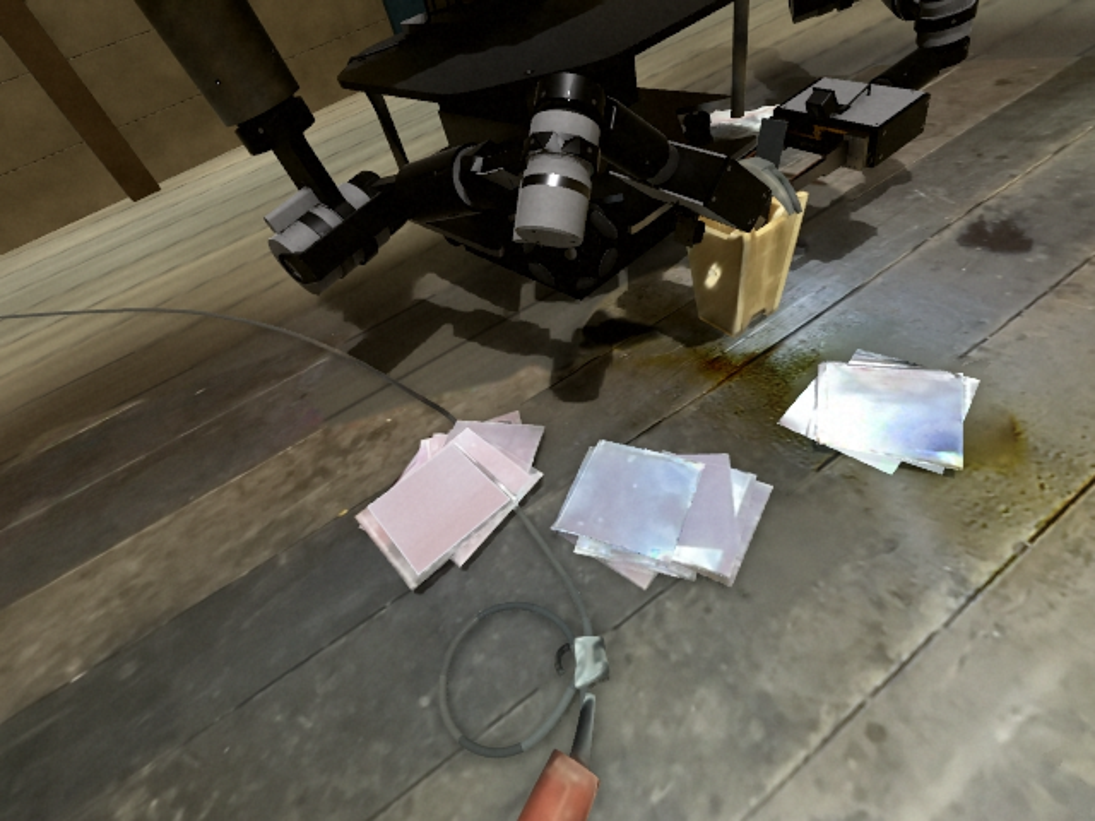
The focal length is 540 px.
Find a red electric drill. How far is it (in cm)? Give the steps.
Location: (558, 797)
Edge pixels: (551, 755), (598, 779)
Apparent size = √((598 − 551)² + (779 − 755)²) = 53 px
Physical size ≈ 3.7 cm
Depth = focal length × physical size ÷ apparent size = 540 × 3.7 ÷ 53 = 37.7 cm
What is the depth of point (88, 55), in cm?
154.5
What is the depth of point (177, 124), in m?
1.741
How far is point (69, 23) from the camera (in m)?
1.495
